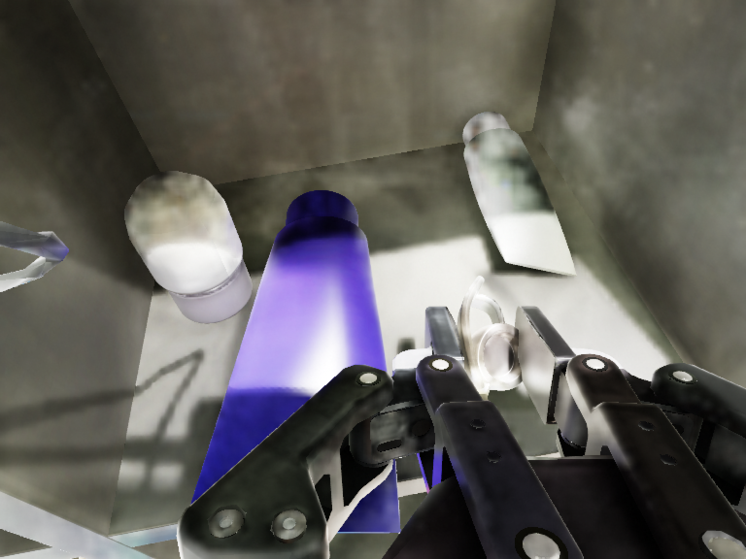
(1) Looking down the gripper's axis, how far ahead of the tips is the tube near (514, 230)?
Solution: 7.2 centimeters
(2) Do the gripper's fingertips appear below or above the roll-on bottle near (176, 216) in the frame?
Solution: below
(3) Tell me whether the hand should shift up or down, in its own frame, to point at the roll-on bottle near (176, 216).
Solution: up
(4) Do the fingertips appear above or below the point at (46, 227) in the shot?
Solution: below
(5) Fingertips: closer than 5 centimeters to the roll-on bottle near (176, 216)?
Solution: no
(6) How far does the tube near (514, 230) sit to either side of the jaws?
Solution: right by 2.9 centimeters
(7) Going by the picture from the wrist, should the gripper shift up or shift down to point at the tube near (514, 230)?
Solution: up
